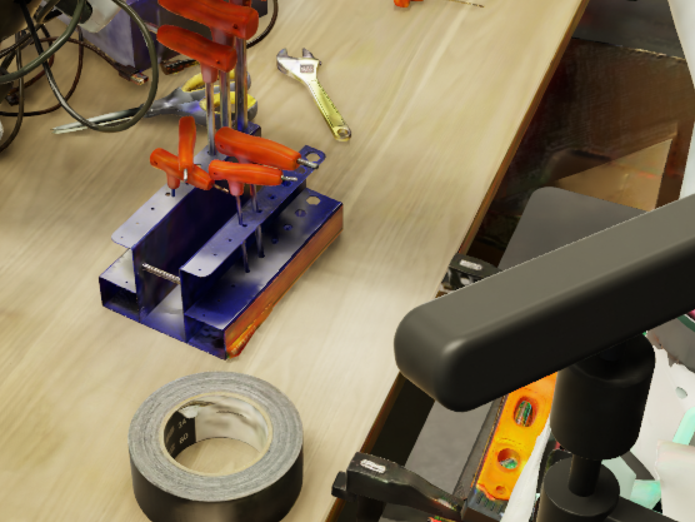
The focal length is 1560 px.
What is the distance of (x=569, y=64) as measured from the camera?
87.56 inches

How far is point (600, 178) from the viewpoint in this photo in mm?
2108

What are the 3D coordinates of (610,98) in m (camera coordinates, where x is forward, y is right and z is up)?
(2.241, 0.379, 0.235)

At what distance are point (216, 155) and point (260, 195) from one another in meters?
0.063

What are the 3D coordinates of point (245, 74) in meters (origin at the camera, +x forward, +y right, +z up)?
(1.330, -0.086, 0.158)

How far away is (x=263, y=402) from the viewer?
1172 mm

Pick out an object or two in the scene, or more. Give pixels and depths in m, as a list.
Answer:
- tall hex key [226,55]: 1.252 m
- duct tape roll [250,495]: 1.107 m
- short orange hex keys [229,139]: 1.243 m

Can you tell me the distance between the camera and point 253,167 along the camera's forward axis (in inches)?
48.60

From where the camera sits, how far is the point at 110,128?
3.747ft

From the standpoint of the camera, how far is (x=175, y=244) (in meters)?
1.308

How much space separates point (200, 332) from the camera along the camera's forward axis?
4.245ft

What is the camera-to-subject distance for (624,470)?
38.79 inches

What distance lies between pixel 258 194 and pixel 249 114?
215mm

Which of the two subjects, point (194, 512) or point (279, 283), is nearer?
point (194, 512)

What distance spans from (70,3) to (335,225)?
0.319 meters

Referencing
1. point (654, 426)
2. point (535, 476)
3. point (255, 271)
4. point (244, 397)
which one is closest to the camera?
point (535, 476)

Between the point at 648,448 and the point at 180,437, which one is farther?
the point at 180,437

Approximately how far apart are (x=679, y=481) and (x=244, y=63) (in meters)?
0.550
